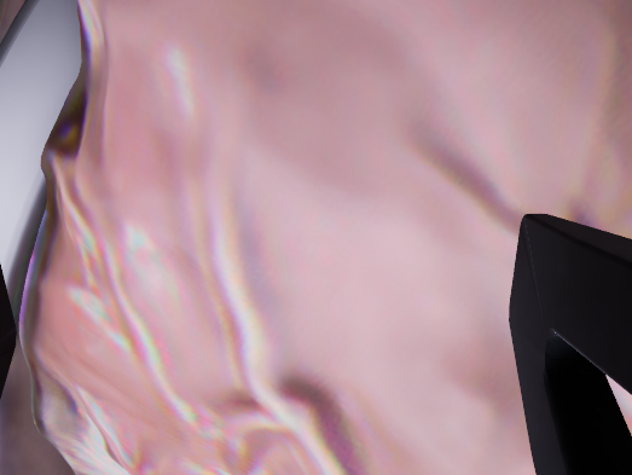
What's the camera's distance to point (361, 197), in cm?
11.7 centimetres or so.
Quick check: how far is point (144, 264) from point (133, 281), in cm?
They're about 0.4 centimetres apart.
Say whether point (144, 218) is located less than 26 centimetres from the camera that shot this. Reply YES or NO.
YES
